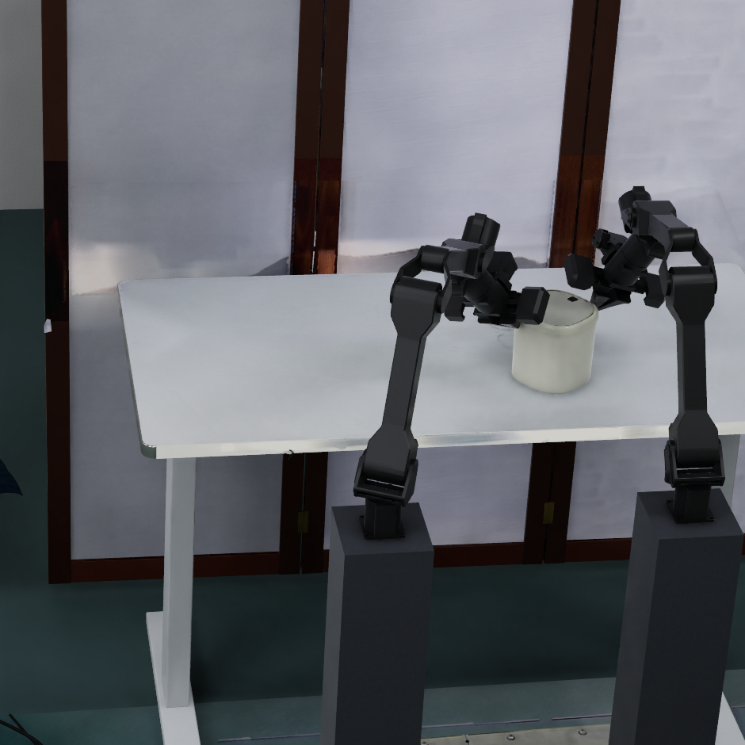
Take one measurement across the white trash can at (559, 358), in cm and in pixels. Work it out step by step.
Actual size ≈ 13.8 cm
Edge pixels: (512, 358), (592, 358)
Size in pixels = 592 - 512 = 80 px
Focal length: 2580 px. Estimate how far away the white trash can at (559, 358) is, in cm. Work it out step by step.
Distance from the camera = focal length * actual size / size in pixels = 2580 * 13.8 / 80 = 445.1 cm
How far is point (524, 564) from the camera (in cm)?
528.6
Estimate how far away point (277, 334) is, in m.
4.556
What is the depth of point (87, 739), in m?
4.723
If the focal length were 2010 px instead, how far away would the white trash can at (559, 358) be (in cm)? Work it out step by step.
Distance from the camera = focal length * actual size / size in pixels = 2010 * 13.8 / 80 = 346.7 cm
